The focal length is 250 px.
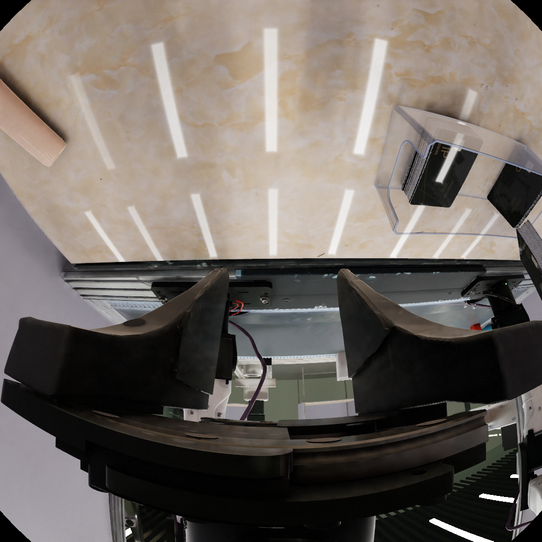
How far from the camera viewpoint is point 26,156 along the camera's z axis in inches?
6.31

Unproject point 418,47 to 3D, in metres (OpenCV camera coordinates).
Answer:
(0.110, -0.167, 0.109)

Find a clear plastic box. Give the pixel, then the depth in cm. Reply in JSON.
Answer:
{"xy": [470, 206], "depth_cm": 21.4}

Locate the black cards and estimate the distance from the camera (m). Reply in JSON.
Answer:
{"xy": [408, 176], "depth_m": 0.205}

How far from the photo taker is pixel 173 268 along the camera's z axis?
383 millimetres

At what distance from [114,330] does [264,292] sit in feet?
1.08

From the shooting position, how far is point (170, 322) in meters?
0.08

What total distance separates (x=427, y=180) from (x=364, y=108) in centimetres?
8.7

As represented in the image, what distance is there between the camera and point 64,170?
7.45 inches

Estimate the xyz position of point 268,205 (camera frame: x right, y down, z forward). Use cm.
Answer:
(-0.2, -6.9, 25.6)

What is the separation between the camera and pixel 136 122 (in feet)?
0.54

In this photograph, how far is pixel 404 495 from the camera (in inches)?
0.73

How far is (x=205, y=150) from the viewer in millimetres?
197

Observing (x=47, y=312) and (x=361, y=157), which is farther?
(x=47, y=312)

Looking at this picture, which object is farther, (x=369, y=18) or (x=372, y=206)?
(x=372, y=206)

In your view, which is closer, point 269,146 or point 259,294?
point 269,146

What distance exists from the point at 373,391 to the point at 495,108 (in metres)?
0.27

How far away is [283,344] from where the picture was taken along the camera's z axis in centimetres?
66.3

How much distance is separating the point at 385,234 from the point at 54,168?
1.326ft
